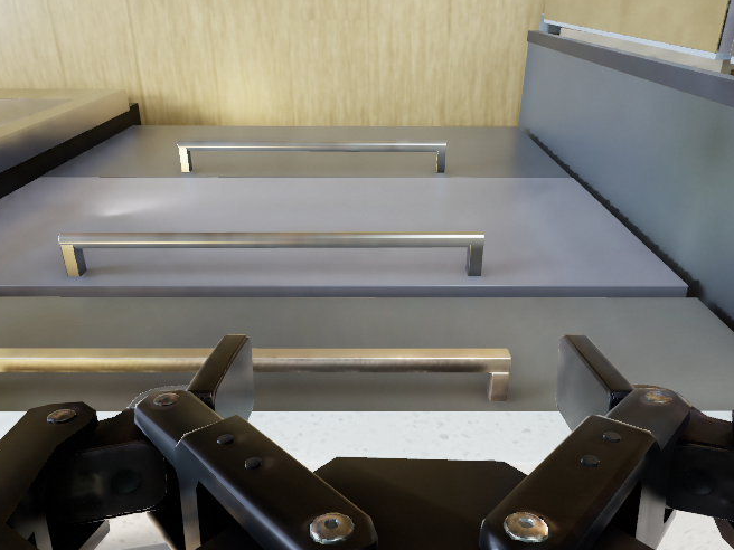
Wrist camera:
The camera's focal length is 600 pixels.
depth of the counter drawer at (375, 158)
Report lengths in centimeters.
Answer:
82.6 centimeters
What is the depth value of the surface at (543, 360) in centimeters?
Answer:
37.7 centimeters
What's the as-the-crow-flies distance from the counter drawer at (375, 158) to the surface at (435, 452) in centimeters?
Answer:
60.6 centimeters
Depth estimate for the surface at (688, 293), please. Report lengths in centimeters.
Answer:
49.4 centimeters
Find the depth of the surface at (267, 200). Report lengths in centimeters.
Answer:
65.8 centimeters
Now determine: the surface at (547, 3) or the surface at (435, 452), which is farther from the camera?
Answer:
The surface at (547, 3)
